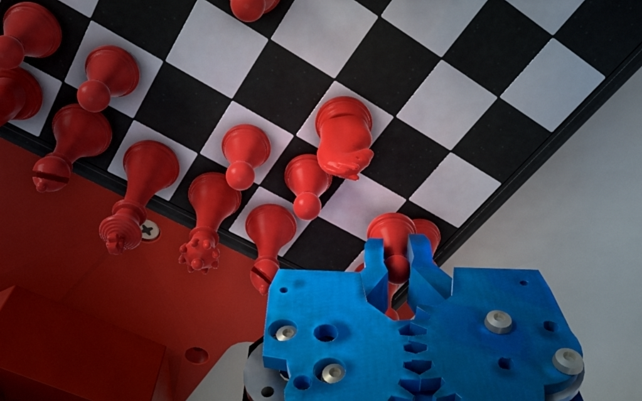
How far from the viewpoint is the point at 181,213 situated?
19.8 cm

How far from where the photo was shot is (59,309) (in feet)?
0.750

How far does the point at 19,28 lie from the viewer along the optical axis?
0.152m

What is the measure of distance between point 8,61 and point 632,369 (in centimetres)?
27.2

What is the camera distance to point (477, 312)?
0.116 m

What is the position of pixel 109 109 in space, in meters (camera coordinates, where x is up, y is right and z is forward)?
(0.027, -0.063, 0.177)

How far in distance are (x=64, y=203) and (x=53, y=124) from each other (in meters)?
0.037

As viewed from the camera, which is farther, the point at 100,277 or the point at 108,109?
the point at 100,277

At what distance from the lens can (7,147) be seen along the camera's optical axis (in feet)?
0.630

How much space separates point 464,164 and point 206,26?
0.289ft

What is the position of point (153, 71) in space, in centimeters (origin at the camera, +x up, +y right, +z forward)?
(3.7, -4.8, 17.0)

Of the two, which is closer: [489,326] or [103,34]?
[489,326]

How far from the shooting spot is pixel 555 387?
0.103m

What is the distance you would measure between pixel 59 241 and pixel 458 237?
141mm

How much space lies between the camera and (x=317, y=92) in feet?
0.571

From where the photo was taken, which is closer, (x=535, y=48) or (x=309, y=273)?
(x=309, y=273)

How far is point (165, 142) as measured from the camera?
183mm
